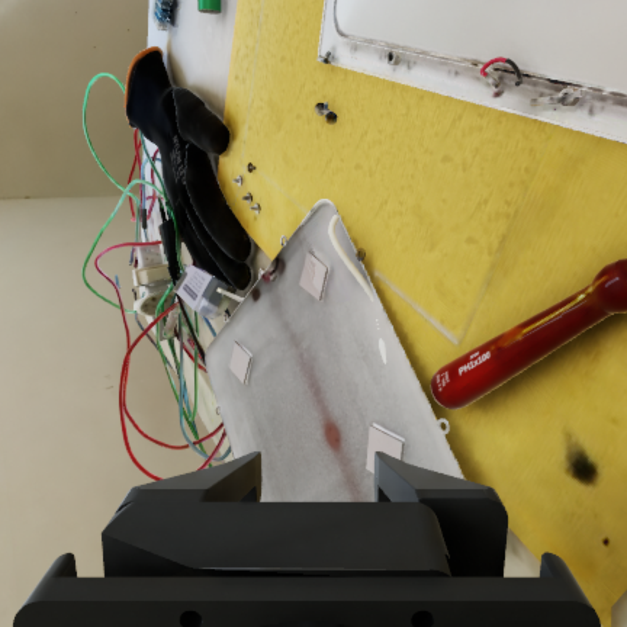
closer to fingertips, the black work glove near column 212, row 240 vs the red handled screwdriver near column 473, row 379: The red handled screwdriver
the black cable near column 169, row 231 forward offset from fingertips along the gripper's axis: 11 inches
gripper tip distance to the white led driver box near column 193, row 289: 11 inches
the surface at column 566, row 103 fingertip range: 6 inches
